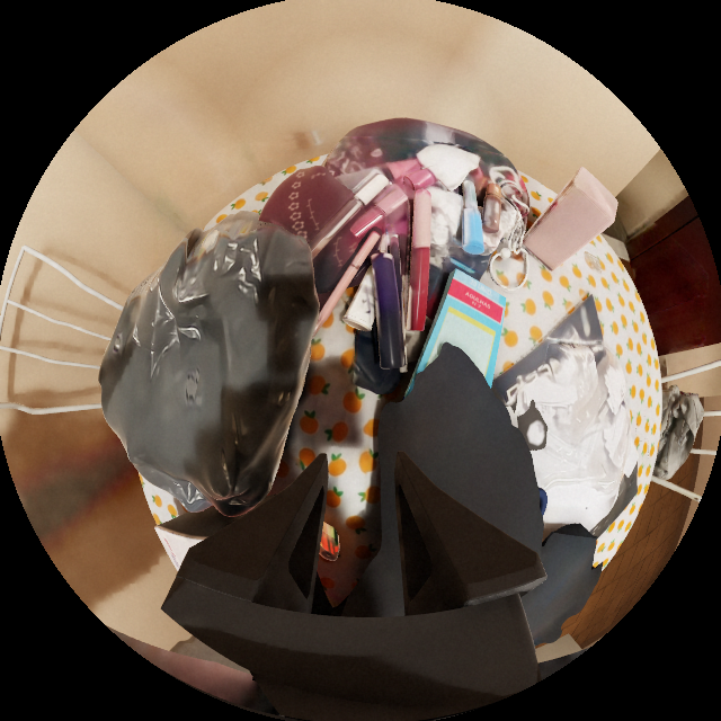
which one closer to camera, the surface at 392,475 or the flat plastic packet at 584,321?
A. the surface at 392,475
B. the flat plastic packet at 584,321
A. the surface at 392,475
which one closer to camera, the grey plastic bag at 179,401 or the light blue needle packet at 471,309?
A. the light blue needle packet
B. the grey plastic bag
B. the grey plastic bag
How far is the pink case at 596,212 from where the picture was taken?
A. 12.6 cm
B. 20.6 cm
A. 12.6 cm
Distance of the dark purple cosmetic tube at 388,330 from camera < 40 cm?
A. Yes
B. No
A. Yes
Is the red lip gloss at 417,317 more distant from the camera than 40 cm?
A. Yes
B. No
B. No
